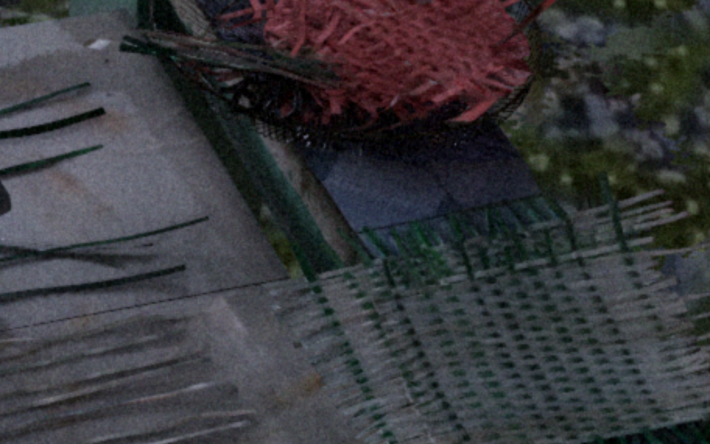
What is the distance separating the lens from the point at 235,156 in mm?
5104

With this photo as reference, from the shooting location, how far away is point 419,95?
4.470m

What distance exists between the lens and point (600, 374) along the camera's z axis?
4147 mm

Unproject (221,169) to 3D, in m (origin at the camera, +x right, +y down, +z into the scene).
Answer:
(-0.160, -0.064, 4.608)

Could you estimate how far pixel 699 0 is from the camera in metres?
6.032

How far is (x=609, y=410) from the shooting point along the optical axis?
13.441ft

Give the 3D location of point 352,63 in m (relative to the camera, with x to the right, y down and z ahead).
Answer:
(-0.003, -0.187, 4.514)

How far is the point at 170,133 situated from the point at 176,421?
56.1cm

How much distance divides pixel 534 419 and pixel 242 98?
0.692 metres

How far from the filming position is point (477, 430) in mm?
4058

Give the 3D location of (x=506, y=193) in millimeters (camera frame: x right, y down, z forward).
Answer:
(174, -32, 4391)

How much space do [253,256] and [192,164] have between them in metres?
0.194

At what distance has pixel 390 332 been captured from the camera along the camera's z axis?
4176 millimetres

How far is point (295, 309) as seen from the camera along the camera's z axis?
4223 millimetres

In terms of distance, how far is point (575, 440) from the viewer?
4.052 meters
